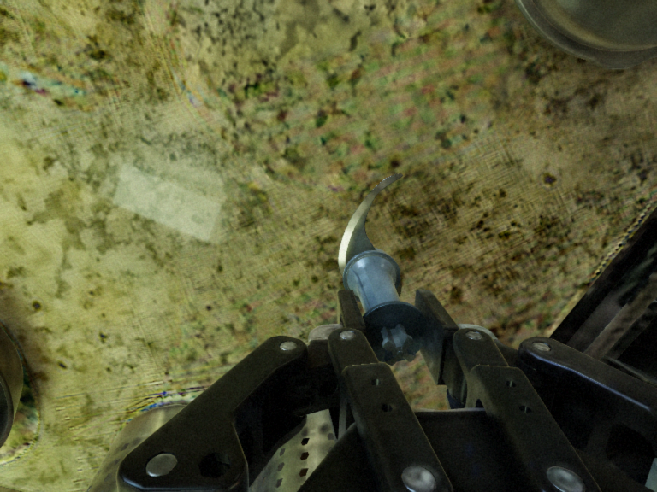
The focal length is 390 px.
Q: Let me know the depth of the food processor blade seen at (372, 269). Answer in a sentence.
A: Relative to the camera, the food processor blade seen at (372, 269) sits at a depth of 0.184 metres.
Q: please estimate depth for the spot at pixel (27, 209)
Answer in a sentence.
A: In this image, the depth of the spot at pixel (27, 209) is roughly 0.243 metres.
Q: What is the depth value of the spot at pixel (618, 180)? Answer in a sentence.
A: The image puts the spot at pixel (618, 180) at a depth of 0.243 metres.
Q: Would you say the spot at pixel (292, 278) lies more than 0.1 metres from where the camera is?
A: Yes
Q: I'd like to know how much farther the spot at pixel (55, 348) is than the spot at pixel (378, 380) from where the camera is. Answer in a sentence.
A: Along the viewing axis, the spot at pixel (55, 348) lies beyond the spot at pixel (378, 380) by 0.190 metres.
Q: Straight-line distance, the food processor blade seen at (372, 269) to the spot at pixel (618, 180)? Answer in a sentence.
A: The distance from the food processor blade seen at (372, 269) to the spot at pixel (618, 180) is 0.177 metres.
